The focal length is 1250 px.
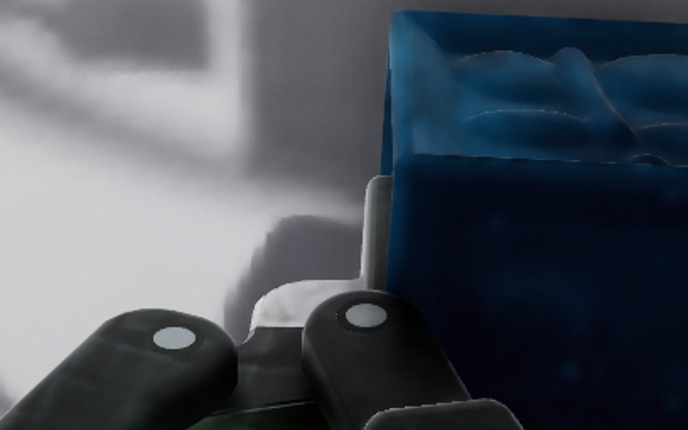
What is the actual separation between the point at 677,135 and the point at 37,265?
11.6cm

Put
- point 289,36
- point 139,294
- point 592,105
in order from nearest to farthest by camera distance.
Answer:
point 592,105 < point 289,36 < point 139,294

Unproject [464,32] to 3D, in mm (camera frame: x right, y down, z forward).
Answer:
(16, -24, 166)

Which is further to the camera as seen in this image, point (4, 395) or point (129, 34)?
point (4, 395)

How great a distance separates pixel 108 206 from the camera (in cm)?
20.6

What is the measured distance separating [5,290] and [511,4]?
0.319 feet

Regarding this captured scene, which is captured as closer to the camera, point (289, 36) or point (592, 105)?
point (592, 105)

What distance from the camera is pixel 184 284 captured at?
0.211 metres

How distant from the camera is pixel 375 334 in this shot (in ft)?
0.393

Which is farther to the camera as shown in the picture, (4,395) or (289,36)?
(4,395)

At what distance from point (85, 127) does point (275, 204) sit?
0.108ft

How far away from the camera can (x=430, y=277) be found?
0.417 ft

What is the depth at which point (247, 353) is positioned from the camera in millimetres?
128

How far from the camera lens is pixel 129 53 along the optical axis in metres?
0.195

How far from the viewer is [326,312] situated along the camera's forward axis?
123 mm

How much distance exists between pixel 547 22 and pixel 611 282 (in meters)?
0.051

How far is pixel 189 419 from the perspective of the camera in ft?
0.369

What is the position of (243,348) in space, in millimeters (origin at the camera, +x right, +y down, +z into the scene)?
(-10, 14, 129)

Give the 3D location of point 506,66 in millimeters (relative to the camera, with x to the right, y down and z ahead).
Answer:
(20, -18, 155)

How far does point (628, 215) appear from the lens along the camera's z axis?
125mm

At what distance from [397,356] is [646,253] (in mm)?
30

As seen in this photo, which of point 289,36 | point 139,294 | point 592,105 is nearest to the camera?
point 592,105

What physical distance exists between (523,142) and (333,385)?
0.038m
